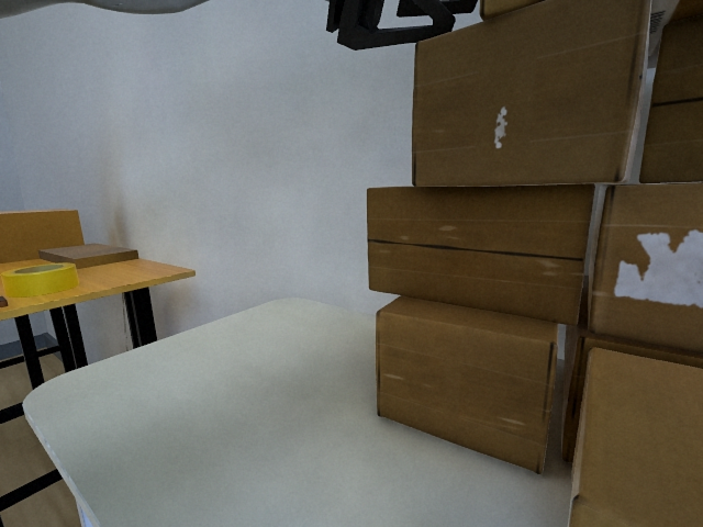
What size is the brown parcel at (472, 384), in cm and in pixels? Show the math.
Real size ≈ 13.0 cm
Edge pixels: (375, 368), (553, 399)
Apparent size = √((553 - 375)² + (399 - 368)²) = 181 px
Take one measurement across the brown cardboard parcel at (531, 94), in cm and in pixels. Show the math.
Real size ≈ 10.2 cm
Edge pixels: (531, 4), (531, 185)
Apparent size = 185 - 4 = 181 px
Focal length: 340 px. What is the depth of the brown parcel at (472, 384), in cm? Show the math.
Depth = focal length × real size / apparent size = 340 × 13.0 / 181 = 24.4 cm
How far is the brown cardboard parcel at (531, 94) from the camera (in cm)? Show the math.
Depth = focal length × real size / apparent size = 340 × 10.2 / 181 = 19.2 cm
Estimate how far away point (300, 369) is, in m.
0.38
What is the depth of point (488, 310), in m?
0.27
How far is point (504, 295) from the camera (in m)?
0.26
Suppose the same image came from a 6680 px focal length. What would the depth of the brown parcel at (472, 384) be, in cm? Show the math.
Depth = focal length × real size / apparent size = 6680 × 13.0 / 181 = 479.8 cm
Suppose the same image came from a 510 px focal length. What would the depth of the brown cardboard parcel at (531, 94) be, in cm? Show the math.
Depth = focal length × real size / apparent size = 510 × 10.2 / 181 = 28.7 cm
